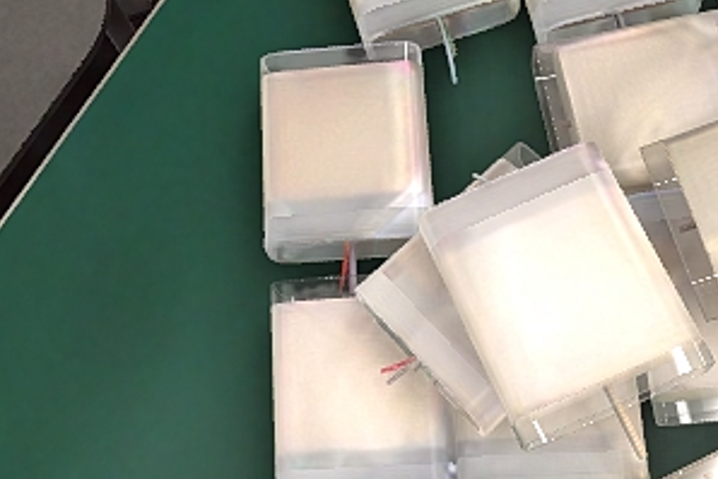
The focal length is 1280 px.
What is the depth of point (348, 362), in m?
0.293
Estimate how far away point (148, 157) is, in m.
0.340
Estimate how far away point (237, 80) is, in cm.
34.5
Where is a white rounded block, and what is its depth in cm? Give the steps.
Location: (509, 246)
Edges: (503, 176), (644, 457)
Size in pixels = sqrt((644 - 503)^2 + (457 - 176)^2) = 314 px
Actual size ≈ 6.1 cm
Distance from the camera = focal length * actual size / size in pixels = 1280 * 6.1 / 314 = 24.9 cm
